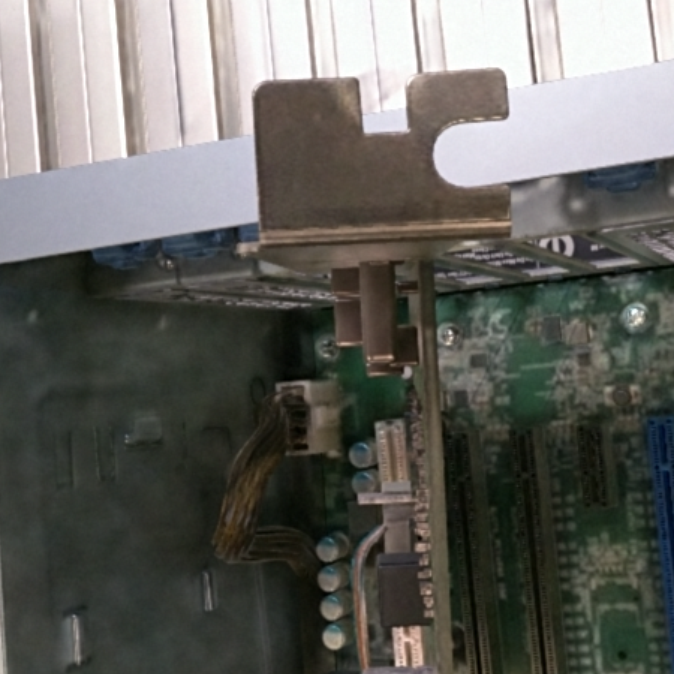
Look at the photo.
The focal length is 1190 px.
The graphics card at <357, 199> is how far from the camera?
=> 9.0 centimetres
Between pixel <532, 65> and pixel <349, 316>, which is nearer the lens?
=> Pixel <349, 316>
depth of pixel <153, 354>
=> 33.0 centimetres
Pixel <153, 354> to the graphics card at <357, 199>, how far?
=> 24.6 centimetres
Can you tell me whether pixel <387, 144> or pixel <454, 274> is closer to the camera?
=> Pixel <387, 144>
How far is pixel <349, 414> from me, looking through this camera?
=> 39.3 centimetres
